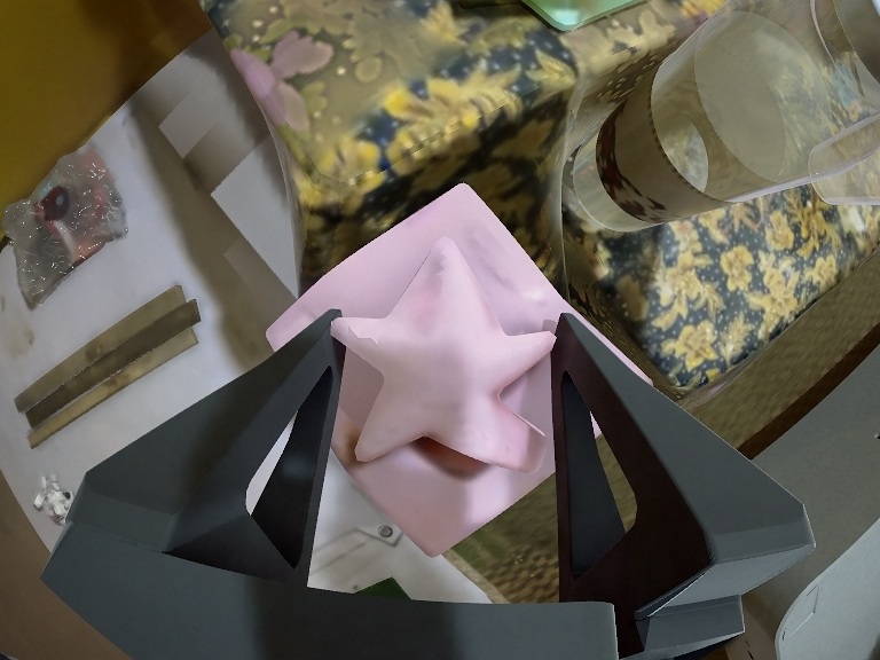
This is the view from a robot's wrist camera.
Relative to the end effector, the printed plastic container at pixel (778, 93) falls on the right.
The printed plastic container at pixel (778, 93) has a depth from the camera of 9 cm.
